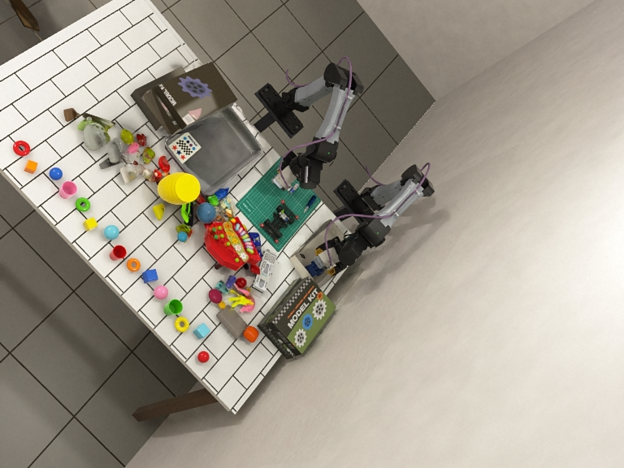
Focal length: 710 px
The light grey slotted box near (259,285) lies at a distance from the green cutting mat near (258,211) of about 0.27 meters.
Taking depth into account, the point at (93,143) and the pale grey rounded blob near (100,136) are 0.04 meters apart.
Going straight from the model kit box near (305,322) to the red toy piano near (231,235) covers 0.37 meters.
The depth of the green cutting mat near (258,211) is 2.45 meters.
